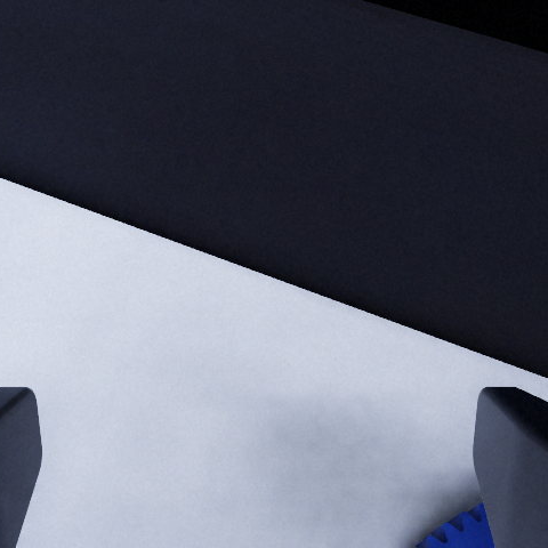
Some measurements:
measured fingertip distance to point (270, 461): 36 millimeters.
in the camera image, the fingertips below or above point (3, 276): Below.
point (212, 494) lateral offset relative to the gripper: Left 8 millimeters.
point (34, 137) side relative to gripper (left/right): Left.
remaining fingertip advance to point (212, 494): 24 millimeters.
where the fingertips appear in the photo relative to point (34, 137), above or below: Below.
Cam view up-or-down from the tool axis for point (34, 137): Up.
